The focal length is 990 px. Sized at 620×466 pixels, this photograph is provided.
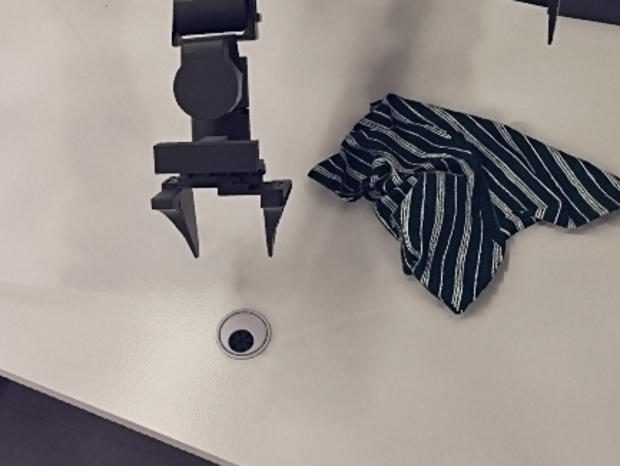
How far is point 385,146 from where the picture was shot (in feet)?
3.753

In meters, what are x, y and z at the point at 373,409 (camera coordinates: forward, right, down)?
(1.006, 0.062, 0.176)

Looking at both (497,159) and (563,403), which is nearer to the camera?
(563,403)

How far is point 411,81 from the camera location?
1.239 metres

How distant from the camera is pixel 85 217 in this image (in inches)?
45.65

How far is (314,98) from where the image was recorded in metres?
1.235

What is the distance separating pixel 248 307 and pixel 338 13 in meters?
0.451

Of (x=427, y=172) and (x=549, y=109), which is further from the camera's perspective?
(x=549, y=109)

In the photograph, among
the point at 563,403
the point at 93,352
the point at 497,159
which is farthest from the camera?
the point at 497,159

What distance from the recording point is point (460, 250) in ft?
3.522

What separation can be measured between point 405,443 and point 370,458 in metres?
0.038

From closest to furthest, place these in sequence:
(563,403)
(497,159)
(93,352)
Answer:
(563,403), (93,352), (497,159)

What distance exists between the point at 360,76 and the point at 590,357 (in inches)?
17.70

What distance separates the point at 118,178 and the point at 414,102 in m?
0.369

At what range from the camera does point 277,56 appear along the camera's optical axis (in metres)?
1.278

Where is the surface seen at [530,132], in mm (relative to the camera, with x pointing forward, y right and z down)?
(1182, 258, -118)

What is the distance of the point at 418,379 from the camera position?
102.0cm

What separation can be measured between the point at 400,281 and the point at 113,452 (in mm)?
904

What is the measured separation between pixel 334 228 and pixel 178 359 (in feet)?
0.753

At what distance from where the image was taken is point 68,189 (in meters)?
1.183

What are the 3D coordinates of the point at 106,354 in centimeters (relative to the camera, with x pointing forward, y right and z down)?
(105.8, -21.8, 13.0)

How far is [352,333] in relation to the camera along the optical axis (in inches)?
41.47
